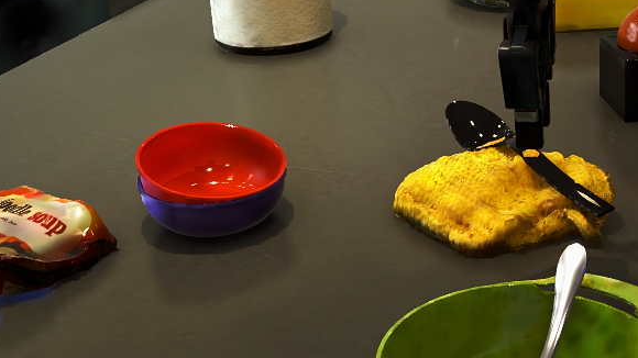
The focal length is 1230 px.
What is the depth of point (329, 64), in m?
1.567
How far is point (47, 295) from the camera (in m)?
1.038
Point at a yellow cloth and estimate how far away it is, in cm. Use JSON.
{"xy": [481, 192], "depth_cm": 110.0}
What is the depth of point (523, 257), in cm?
106.8
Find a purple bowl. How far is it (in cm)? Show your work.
Pixel: (245, 216)
Edge pixels: (145, 207), (279, 202)
Apparent size = √((279 − 145)² + (207 − 202)²) = 134 px
Physical size ≈ 12.1 cm
Depth = focal length × physical size ÷ apparent size = 1230 × 12.1 ÷ 134 = 111.1 cm
